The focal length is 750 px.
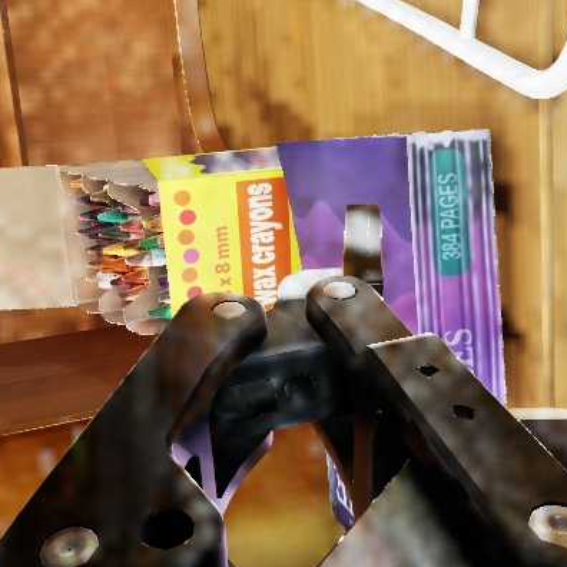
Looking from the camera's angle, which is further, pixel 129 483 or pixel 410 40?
pixel 410 40

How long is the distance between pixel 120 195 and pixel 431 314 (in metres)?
0.178

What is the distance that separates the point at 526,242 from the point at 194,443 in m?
0.142

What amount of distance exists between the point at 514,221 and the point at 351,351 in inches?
5.05

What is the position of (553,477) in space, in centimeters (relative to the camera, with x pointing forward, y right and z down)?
(7.8, 2.8, 2.0)

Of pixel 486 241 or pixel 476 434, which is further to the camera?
pixel 486 241

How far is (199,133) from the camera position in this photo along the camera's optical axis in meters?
0.581

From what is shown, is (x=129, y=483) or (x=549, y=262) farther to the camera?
(x=549, y=262)

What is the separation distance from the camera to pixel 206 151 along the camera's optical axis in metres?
0.562

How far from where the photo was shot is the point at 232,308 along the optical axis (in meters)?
0.120

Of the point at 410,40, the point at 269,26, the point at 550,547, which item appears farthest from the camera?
the point at 269,26

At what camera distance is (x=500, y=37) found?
0.209m

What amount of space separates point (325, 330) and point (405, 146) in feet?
0.353

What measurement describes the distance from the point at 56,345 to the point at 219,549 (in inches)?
22.50

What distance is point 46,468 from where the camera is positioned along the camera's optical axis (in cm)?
42.5

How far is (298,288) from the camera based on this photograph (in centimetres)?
13.5

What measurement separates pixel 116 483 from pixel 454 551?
0.124 feet

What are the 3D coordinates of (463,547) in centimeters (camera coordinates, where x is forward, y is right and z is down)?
(8.0, 1.9, 2.8)

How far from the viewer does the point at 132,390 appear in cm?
10.2

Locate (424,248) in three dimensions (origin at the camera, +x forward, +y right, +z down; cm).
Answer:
(21.2, 4.0, -1.0)

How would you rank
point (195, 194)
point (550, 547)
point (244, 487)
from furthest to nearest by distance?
point (244, 487) > point (195, 194) > point (550, 547)

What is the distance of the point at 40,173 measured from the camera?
0.368 meters

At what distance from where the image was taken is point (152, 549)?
0.078m
